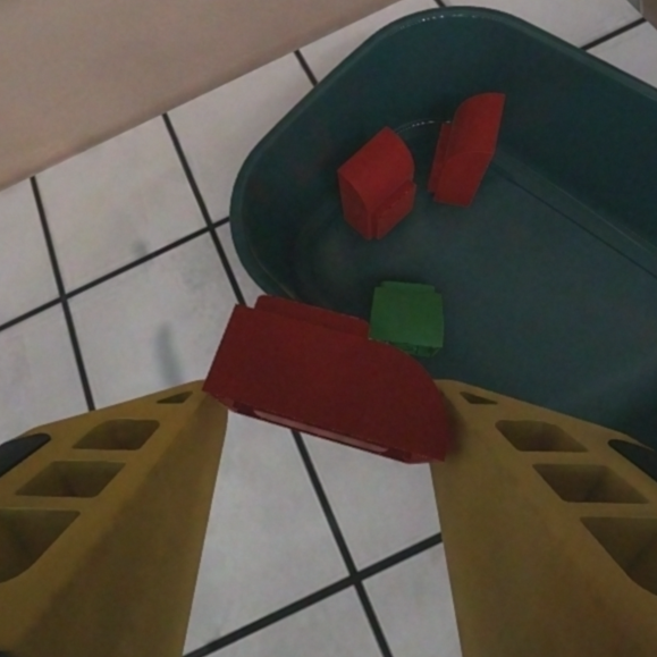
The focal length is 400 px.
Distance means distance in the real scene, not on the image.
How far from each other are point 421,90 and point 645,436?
0.659 ft

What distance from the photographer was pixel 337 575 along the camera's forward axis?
0.19 metres

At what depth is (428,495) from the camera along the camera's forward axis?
0.20 metres

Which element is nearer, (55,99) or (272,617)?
(272,617)

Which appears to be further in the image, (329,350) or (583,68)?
(583,68)

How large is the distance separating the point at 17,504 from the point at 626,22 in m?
0.36

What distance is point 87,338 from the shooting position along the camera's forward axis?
232mm

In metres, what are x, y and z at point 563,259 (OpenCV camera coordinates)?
(0.121, -0.037, 0.206)

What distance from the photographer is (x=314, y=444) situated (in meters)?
0.21

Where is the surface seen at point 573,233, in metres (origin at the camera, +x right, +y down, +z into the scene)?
(0.128, -0.051, 0.209)

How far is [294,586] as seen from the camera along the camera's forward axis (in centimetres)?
19.5

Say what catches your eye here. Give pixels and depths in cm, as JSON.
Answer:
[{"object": "red toy brick", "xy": [287, 370], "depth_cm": 8.0}]

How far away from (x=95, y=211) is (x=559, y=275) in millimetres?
276

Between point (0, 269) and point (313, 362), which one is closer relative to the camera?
point (313, 362)

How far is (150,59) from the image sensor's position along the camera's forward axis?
0.23 meters

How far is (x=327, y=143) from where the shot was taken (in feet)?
0.64

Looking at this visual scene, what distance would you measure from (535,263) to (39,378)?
0.927ft

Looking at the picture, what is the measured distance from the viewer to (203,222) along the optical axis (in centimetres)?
23.9
